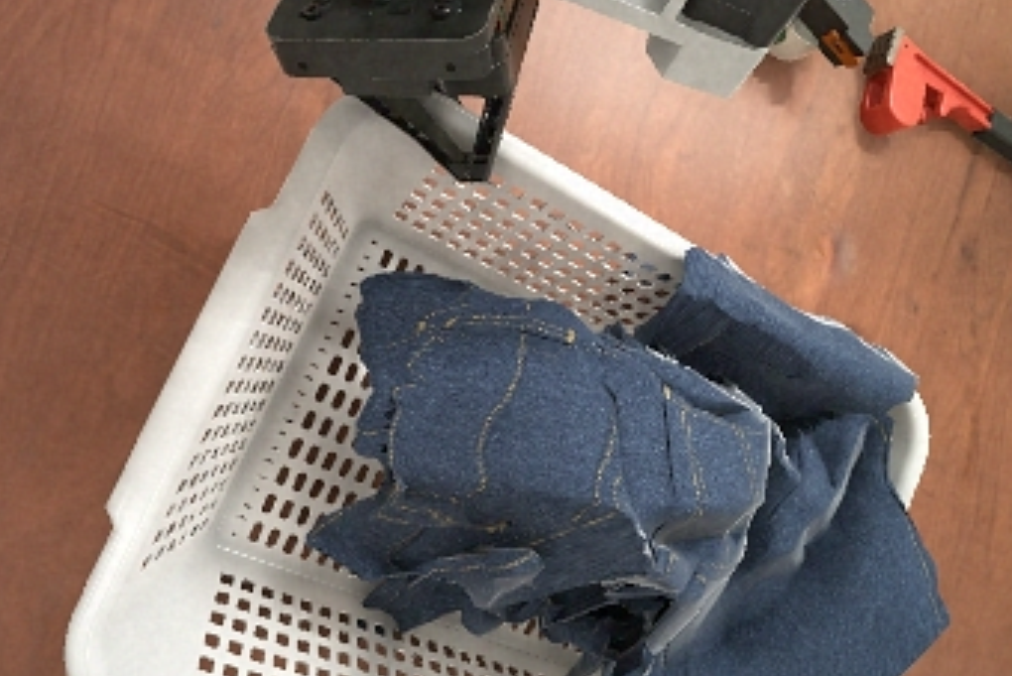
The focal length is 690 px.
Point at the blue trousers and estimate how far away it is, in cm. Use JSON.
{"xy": [760, 433], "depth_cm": 28.7}
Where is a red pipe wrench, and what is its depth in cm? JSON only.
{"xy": [900, 102], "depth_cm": 47.4}
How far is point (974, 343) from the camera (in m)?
0.543
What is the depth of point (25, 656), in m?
0.329
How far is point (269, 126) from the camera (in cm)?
35.9
